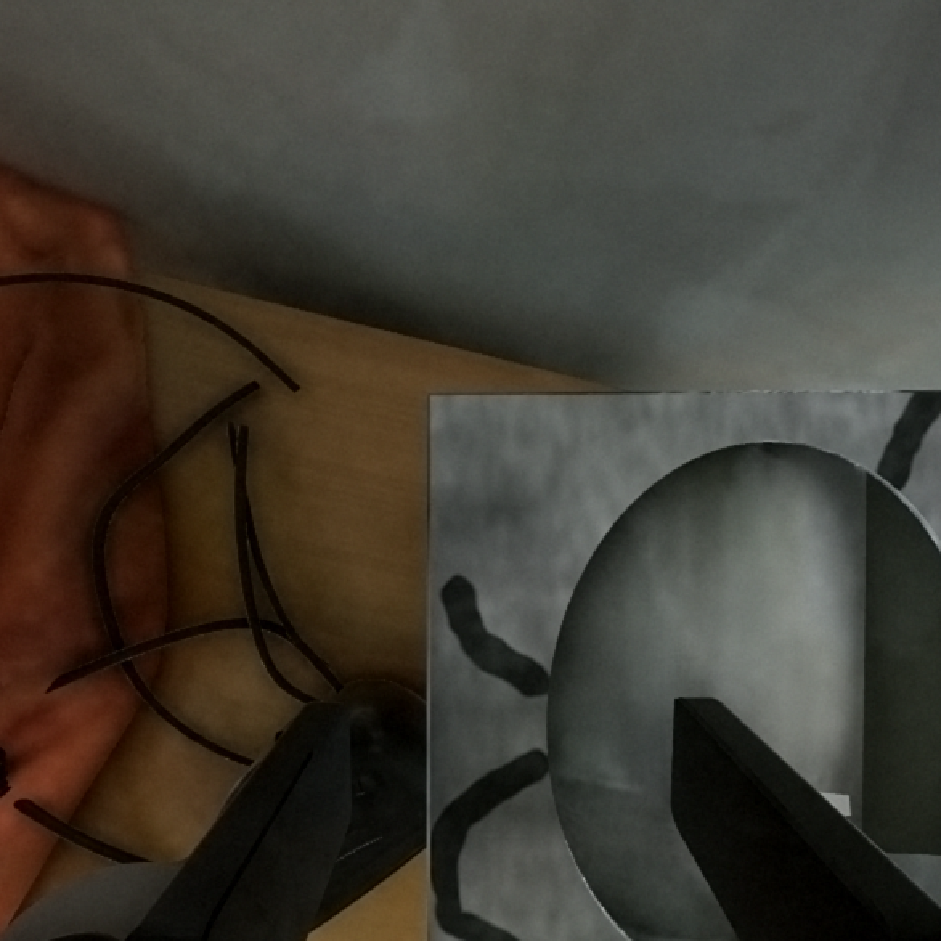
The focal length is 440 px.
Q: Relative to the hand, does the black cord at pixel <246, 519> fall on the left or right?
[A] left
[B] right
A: A
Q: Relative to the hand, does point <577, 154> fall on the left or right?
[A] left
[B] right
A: B
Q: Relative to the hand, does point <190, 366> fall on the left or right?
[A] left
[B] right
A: A
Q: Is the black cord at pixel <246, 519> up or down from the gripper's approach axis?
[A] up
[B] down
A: A
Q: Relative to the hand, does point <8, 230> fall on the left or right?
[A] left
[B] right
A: A
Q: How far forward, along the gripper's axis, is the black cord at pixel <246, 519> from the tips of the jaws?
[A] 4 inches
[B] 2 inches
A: A
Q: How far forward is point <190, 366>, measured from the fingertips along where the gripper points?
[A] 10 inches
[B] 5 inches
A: B
